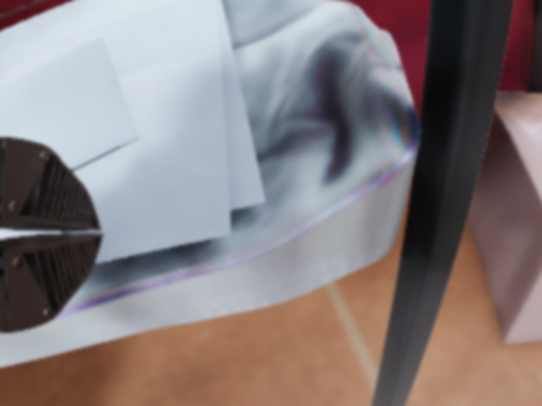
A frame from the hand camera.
est. distance the white paper at x=147, y=41 to the spot at x=189, y=384 (cm) ... 46.5
distance camera to the spot at x=195, y=149 (cm) ... 23.6
the white paper at x=147, y=41-to-spot at x=187, y=335 depth gap (cm) ... 36.1
distance from the spot at x=187, y=335 to the spot at x=497, y=255 (cm) ... 44.5
